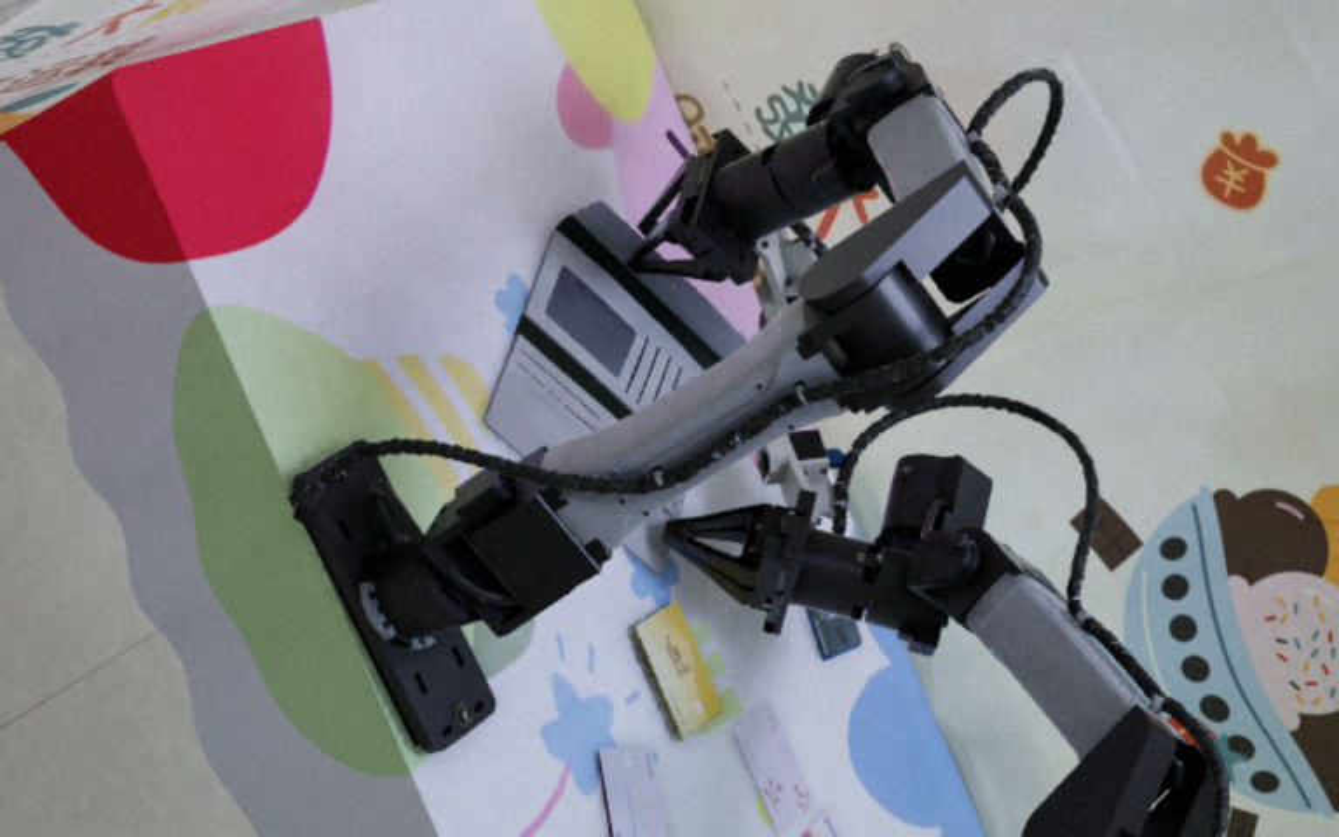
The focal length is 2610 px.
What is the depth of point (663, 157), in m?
2.04
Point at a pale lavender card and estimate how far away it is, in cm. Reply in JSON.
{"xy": [633, 783], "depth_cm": 181.1}
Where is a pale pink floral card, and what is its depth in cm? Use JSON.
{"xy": [788, 792], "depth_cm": 193.9}
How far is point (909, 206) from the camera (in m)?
1.53
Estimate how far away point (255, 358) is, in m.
1.66
